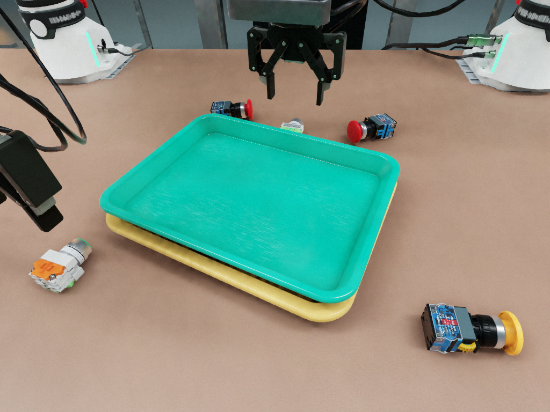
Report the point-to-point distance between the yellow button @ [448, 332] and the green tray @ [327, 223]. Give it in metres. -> 0.168 m
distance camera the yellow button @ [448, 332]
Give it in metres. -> 0.301 m
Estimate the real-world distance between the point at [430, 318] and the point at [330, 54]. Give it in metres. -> 0.763 m
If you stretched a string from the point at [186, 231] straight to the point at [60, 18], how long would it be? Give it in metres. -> 0.647 m
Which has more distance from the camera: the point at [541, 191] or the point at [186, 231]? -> The point at [541, 191]
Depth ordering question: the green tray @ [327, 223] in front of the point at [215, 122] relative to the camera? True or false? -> True
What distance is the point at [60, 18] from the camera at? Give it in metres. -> 0.709 m
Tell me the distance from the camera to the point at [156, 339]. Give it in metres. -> 0.337 m
